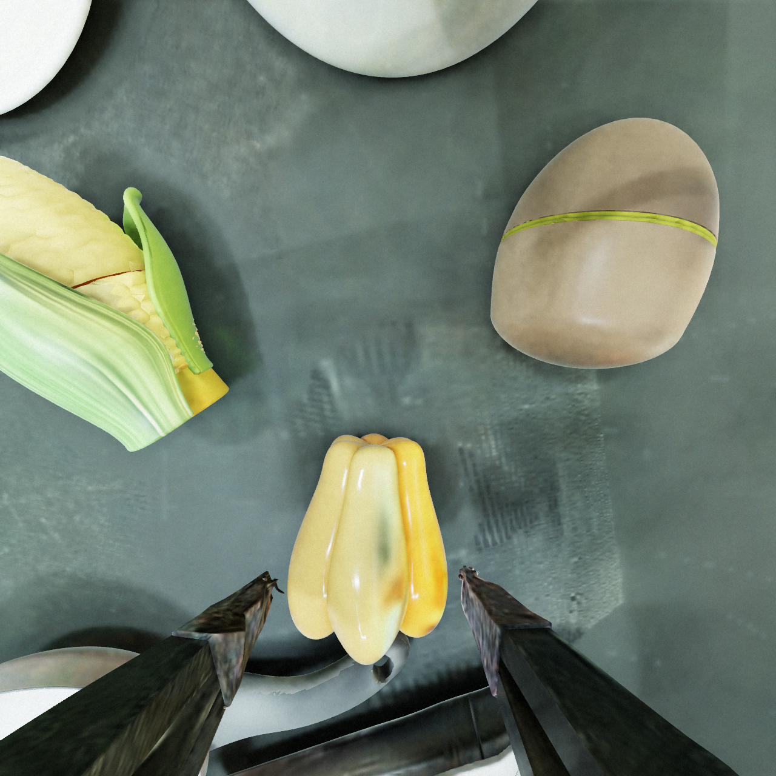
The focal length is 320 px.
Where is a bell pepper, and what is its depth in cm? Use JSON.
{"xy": [357, 555], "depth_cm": 8.3}
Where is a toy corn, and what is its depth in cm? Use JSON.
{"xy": [96, 345], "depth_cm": 7.3}
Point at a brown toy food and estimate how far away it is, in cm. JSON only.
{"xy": [584, 266], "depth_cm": 6.7}
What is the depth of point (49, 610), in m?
0.14
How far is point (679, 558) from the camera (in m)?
0.13
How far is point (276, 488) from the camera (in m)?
0.13
